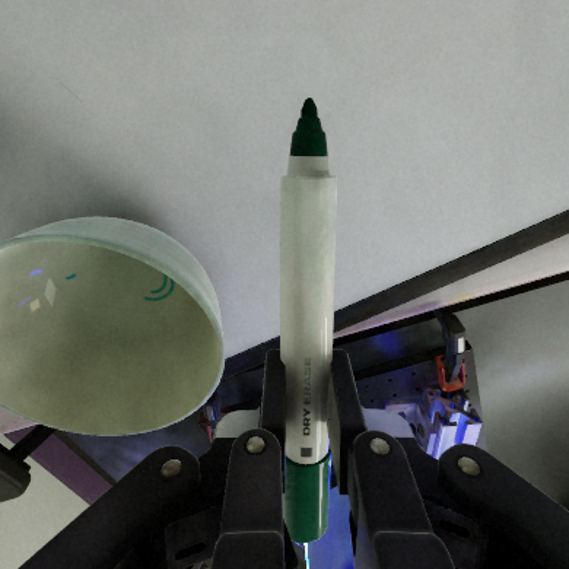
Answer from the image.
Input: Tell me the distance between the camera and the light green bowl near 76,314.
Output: 26.3 centimeters
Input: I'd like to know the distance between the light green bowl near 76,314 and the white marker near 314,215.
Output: 23.6 centimeters
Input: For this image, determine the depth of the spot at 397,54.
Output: 17.6 centimeters
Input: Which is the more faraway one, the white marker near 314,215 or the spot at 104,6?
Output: the spot at 104,6
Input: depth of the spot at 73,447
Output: 174.9 centimeters
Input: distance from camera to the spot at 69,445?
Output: 174.1 centimeters
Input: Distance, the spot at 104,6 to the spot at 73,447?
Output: 200.2 centimeters
